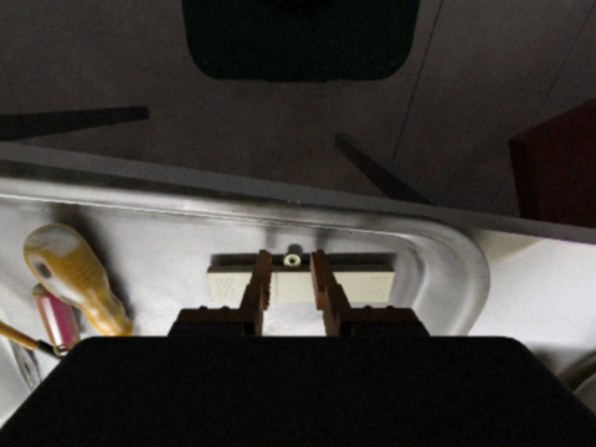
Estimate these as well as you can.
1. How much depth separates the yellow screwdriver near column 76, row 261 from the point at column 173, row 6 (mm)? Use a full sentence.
From the viewpoint, the point at column 173, row 6 is farther than the yellow screwdriver near column 76, row 261 by approximately 573 millimeters.
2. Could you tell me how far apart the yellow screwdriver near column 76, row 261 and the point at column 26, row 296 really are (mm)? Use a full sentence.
From the yellow screwdriver near column 76, row 261 to the point at column 26, row 296 it is 81 millimeters.
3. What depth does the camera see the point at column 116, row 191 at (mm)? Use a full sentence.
The estimated depth of the point at column 116, row 191 from the camera is 109 millimeters.
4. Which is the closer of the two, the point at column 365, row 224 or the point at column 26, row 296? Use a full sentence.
Of the two, the point at column 365, row 224 and the point at column 26, row 296, the one nearest the camera is the point at column 365, row 224.
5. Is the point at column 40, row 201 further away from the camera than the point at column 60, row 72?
nope
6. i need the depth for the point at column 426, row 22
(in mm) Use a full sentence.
The depth of the point at column 426, row 22 is 763 millimeters.
